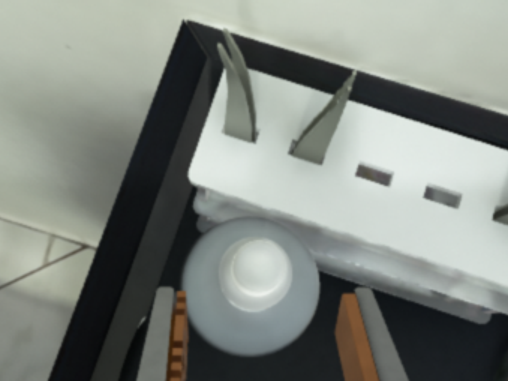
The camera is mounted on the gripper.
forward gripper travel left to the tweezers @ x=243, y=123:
5.1 cm.
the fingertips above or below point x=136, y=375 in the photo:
Above.
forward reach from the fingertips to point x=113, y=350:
2.7 cm.
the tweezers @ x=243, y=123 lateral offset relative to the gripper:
Left by 0.4 cm.
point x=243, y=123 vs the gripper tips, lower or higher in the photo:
Higher.
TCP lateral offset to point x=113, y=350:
Left by 4.6 cm.
